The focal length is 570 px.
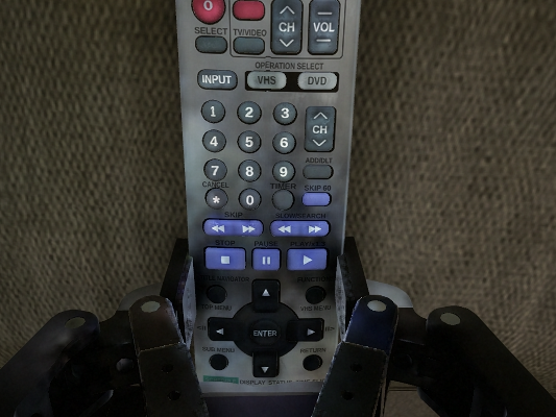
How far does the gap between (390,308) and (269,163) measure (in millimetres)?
54

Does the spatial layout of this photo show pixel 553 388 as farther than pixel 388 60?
Yes

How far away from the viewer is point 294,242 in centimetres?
18.1

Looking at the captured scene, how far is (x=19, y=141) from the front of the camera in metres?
0.203

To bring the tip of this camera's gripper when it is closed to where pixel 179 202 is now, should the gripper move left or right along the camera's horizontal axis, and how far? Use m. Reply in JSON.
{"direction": "left", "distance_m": 0.033}

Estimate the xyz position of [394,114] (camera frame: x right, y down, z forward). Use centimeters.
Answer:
(4.0, -3.2, 19.5)

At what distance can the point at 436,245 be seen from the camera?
0.219m

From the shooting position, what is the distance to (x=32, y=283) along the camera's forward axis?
0.229m

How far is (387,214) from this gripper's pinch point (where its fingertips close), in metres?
0.048

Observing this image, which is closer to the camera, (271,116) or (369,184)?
(271,116)

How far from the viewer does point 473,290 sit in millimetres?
230

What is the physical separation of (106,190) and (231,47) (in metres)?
0.082

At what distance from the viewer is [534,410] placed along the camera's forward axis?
0.403 ft

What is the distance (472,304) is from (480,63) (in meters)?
0.099

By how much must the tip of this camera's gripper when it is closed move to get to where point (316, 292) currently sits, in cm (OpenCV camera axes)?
(1.7, 1.0, -1.7)

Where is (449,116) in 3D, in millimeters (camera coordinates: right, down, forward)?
(58, -31, 194)

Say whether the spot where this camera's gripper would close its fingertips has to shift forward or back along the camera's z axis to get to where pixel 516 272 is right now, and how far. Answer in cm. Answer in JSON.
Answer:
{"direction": "forward", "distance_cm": 2.2}

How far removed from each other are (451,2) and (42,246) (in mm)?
170

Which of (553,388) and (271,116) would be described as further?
(553,388)

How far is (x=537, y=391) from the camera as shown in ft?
0.419

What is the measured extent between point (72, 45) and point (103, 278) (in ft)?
0.298

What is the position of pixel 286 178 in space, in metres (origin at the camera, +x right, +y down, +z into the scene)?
(0.002, -0.009, 0.171)

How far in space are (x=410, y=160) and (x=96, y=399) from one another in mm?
127

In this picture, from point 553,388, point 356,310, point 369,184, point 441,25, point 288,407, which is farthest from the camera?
point 553,388

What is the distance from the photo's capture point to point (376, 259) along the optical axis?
222mm

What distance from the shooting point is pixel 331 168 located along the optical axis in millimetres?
172

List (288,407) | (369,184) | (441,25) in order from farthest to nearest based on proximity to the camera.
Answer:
(369,184) → (441,25) → (288,407)
